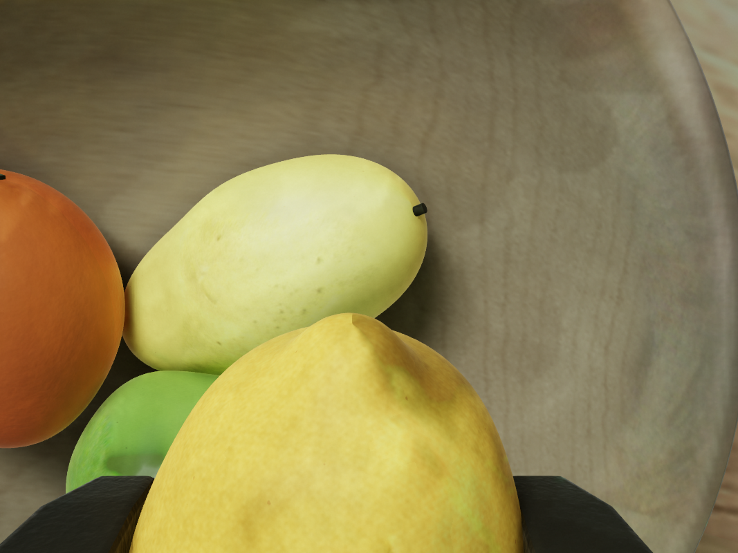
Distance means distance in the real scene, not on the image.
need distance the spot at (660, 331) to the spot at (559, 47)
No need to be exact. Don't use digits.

Eight centimetres.

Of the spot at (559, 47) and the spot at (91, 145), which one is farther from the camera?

The spot at (91, 145).

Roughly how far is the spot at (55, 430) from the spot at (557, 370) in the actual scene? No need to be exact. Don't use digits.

Fifteen centimetres.

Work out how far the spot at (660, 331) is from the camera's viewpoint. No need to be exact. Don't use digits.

Twenty-two centimetres.

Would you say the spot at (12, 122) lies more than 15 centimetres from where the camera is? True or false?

True.

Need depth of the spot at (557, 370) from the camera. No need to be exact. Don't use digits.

Twenty-six centimetres.

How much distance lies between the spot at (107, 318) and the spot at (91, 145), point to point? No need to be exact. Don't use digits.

Seven centimetres.

